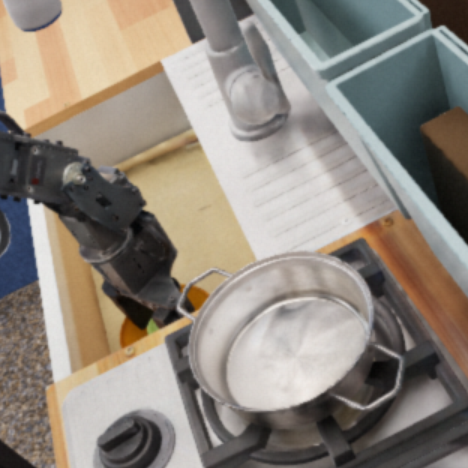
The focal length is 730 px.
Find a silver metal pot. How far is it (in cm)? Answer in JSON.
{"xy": [308, 315], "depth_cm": 40.5}
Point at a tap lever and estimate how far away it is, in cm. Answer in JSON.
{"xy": [246, 90], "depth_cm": 51.7}
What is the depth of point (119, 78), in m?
0.704
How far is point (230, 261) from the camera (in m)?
0.636
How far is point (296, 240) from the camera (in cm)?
48.9
